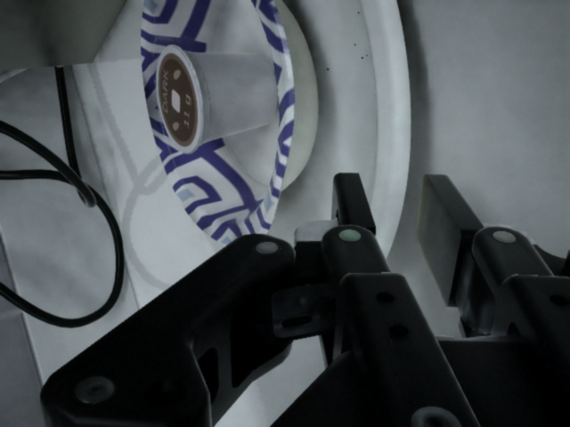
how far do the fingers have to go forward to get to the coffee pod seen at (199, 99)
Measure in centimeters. about 9.0 centimeters
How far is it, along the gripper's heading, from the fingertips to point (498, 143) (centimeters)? about 2.1 centimeters
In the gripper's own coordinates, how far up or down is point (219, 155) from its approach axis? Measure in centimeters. down: 4.1 centimeters
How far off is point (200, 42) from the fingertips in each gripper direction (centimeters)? left: 7.2 centimeters; up: 1.9 centimeters; forward: 17.1 centimeters
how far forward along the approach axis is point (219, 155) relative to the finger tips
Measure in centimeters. about 15.3 centimeters
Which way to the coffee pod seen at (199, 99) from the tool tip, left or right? left
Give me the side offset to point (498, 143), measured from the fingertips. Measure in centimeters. right: 4.0 centimeters
